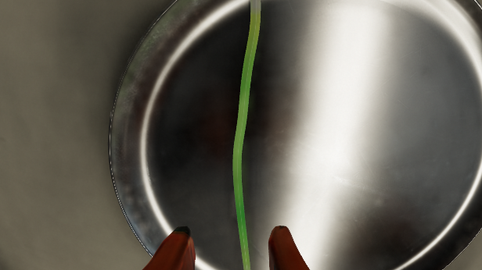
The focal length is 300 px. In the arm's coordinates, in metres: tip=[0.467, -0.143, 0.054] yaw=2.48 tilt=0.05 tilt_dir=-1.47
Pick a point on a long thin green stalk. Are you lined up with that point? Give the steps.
Long thin green stalk: at (246, 69)
Where the gripper would land: (238, 193)
Error right in the picture ~ 0.005 m
Error up in the picture ~ 0.072 m
Picture right, in the arm's axes = (cos(yaw), sin(yaw)) = (cos(2.48), sin(2.48)) = (-0.789, 0.614)
Picture up, in the arm's axes = (-sin(yaw), cos(yaw)) = (-0.614, -0.789)
Move = error right * picture right + error up * picture up = 0.005 * (-0.789, 0.614) + 0.072 * (-0.614, -0.789) = (-0.048, -0.054) m
Goal = tip + move = (0.467, -0.143) + (-0.048, -0.054) = (0.419, -0.197) m
Length of the move = sqrt((-0.048)**2 + (-0.054)**2) = 0.072 m
Lined up (within 0.02 m)? 0.072 >= 0.02, so no
